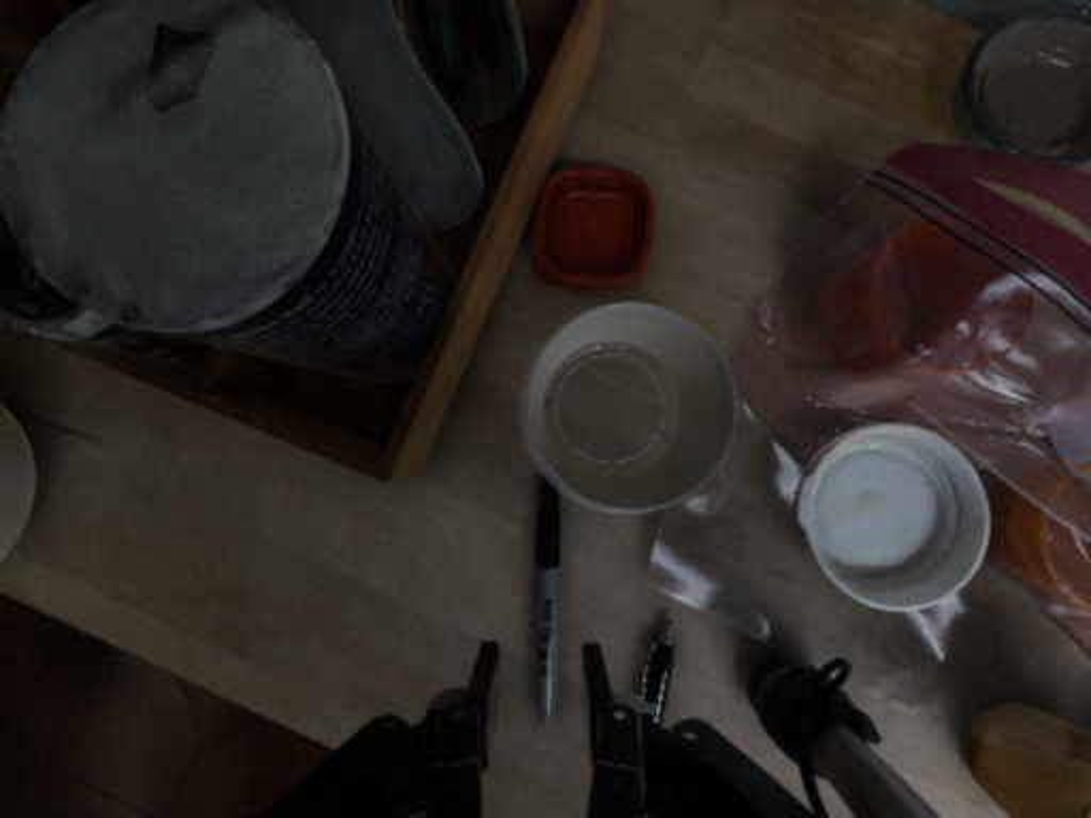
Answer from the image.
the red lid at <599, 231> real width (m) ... 0.067
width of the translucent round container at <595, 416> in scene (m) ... 0.095
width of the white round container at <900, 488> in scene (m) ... 0.096
